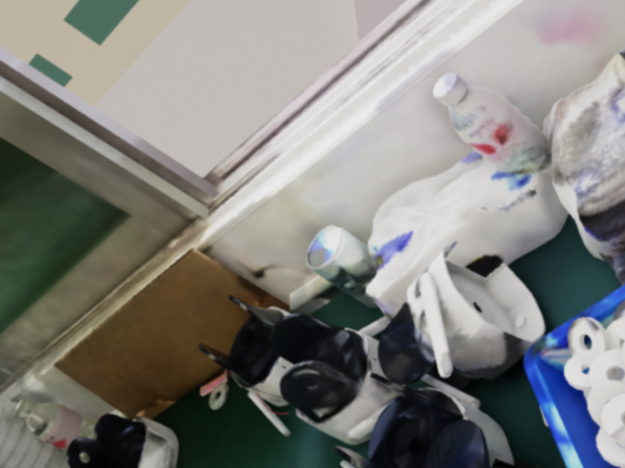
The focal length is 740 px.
The white plastic bag near (614, 116) lies at roughly 29 in from the camera.
The distance between the lens and point (576, 256) is 31 in.
In this photo, of point (616, 213) and point (268, 158), the one closer to the camera is point (616, 213).
